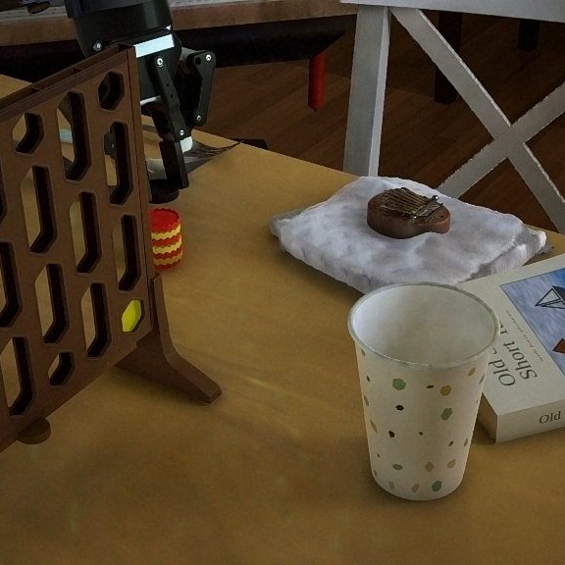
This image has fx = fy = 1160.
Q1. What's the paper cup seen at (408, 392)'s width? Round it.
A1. I'd estimate 3 in.

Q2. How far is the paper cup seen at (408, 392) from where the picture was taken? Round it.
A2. That's 26 in.

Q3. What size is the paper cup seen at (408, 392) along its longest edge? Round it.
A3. Around 5 in long.

